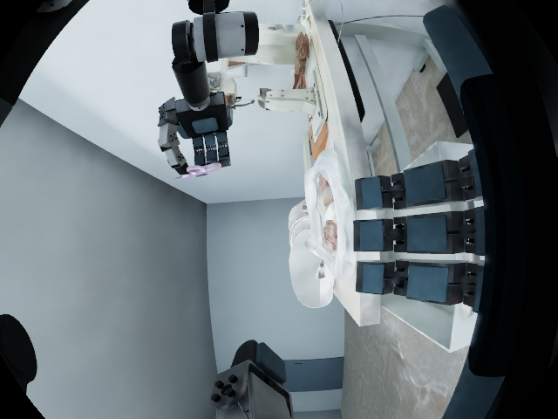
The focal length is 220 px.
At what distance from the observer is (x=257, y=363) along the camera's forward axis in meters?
0.08

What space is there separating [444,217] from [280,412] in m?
0.14

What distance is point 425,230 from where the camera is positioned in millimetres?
117

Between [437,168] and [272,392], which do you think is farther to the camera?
[437,168]

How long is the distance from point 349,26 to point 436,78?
1.957ft

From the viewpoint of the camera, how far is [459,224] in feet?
0.33

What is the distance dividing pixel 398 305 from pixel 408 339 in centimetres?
164.6

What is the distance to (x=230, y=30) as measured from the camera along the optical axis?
190mm

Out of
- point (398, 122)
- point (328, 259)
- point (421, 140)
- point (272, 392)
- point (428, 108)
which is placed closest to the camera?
point (272, 392)

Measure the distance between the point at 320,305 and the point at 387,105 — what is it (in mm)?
755

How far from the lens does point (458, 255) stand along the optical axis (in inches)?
5.46

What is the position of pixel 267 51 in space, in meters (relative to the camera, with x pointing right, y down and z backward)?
(-0.044, -0.594, -0.660)

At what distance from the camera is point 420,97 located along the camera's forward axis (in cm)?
108.3

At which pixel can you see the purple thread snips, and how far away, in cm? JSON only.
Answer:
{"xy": [193, 172], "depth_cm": 42.6}

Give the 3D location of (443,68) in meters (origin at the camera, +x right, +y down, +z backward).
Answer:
(0.801, -0.686, -0.675)

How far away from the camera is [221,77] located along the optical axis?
22.84 inches

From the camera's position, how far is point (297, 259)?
0.65 metres

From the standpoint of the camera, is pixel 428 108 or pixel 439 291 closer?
pixel 439 291
